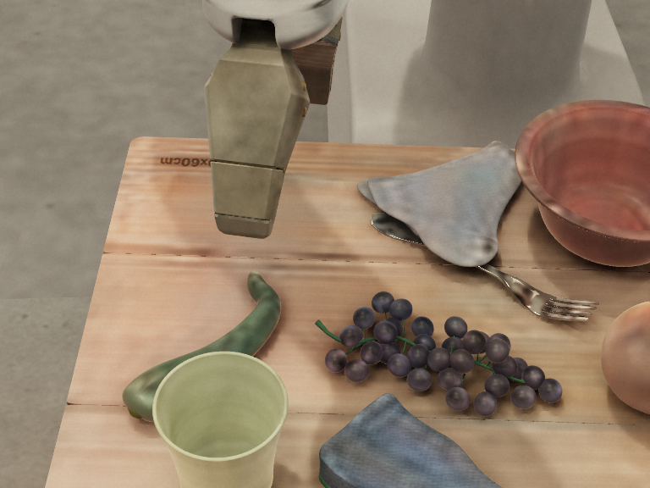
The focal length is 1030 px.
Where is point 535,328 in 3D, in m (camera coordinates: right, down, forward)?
(0.157, 0.063, 0.771)

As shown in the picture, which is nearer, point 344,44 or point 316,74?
point 316,74

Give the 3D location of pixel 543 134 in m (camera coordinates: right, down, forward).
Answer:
(0.176, -0.088, 0.828)

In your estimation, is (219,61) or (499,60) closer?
(219,61)

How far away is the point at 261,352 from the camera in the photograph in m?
0.750

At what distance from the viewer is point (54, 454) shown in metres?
0.685

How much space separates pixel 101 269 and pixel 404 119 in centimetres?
48.5

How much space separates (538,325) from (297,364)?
184mm

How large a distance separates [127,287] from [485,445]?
0.295m

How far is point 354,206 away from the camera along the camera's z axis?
862mm

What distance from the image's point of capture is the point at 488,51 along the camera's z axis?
3.570 feet

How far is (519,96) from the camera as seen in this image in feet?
3.678

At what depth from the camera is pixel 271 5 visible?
1.620ft

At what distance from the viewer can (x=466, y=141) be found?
115.7cm

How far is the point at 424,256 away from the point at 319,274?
86mm

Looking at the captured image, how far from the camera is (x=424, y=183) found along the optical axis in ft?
2.838
